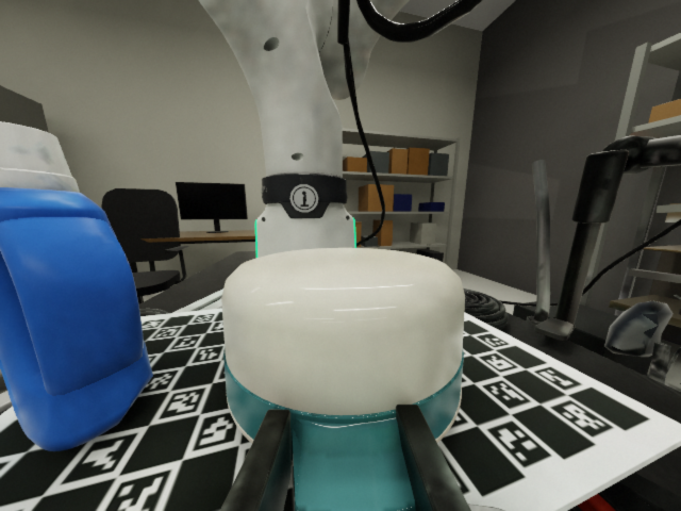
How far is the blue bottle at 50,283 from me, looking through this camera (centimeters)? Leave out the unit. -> 6.8
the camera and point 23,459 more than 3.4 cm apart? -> Yes.
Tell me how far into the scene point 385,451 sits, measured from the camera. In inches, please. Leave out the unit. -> 2.4
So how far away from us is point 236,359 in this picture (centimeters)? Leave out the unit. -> 8.0
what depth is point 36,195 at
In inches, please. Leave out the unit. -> 3.1
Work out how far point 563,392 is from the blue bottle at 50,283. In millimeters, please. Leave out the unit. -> 227
